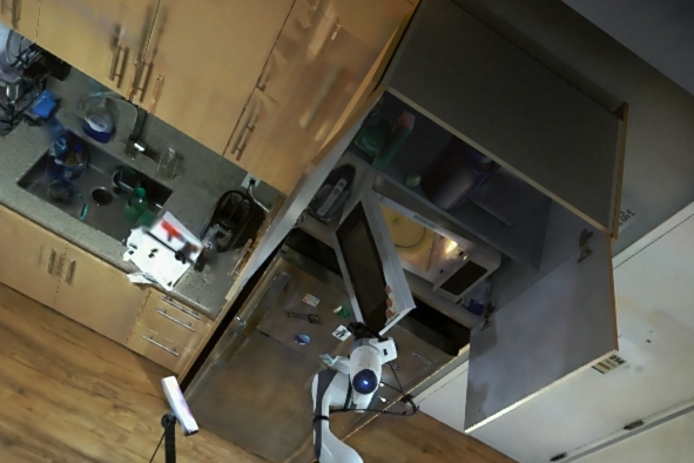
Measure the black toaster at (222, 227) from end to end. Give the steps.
Actual size ≈ 31.0 cm
Edge pixels: (208, 249), (244, 194)
Size in the image = √((244 − 208)² + (249 − 194)²) = 66 px
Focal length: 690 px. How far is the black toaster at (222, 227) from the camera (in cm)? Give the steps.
Depth = focal length × actual size ÷ size in the image = 690 × 31.0 ÷ 66 = 324.1 cm
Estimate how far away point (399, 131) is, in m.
2.047
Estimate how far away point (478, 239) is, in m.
2.342
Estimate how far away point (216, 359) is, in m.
3.079
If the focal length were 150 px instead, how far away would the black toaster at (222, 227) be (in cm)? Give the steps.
Depth = focal length × actual size ÷ size in the image = 150 × 31.0 ÷ 66 = 70.5 cm
